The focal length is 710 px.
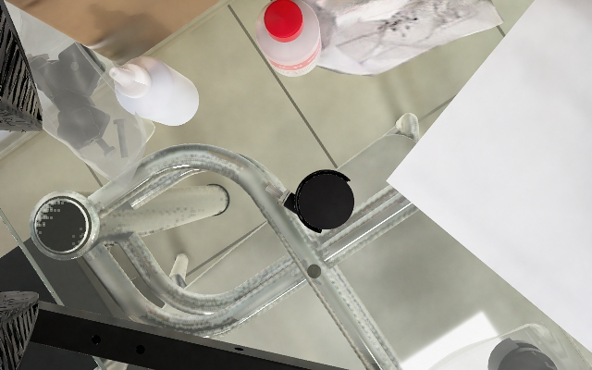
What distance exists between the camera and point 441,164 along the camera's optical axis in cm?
52.3

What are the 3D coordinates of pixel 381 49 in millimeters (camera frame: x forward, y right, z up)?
(511, 61, 97)

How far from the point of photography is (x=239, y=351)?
514 millimetres

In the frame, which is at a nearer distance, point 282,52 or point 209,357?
point 282,52

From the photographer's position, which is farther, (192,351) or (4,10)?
(192,351)

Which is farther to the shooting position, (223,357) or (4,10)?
(223,357)

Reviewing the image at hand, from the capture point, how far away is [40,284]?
102.1 cm

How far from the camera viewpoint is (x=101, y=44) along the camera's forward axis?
0.466 metres

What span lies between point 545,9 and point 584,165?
0.381 feet

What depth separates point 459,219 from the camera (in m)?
0.523

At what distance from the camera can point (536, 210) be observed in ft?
1.705

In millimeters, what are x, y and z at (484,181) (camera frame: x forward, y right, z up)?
(522, 137, 2)

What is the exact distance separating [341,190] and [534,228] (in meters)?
0.147

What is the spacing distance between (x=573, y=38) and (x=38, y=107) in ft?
1.425

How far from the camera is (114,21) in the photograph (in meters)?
0.442

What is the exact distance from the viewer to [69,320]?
51.6 centimetres

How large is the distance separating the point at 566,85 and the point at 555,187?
0.074 m
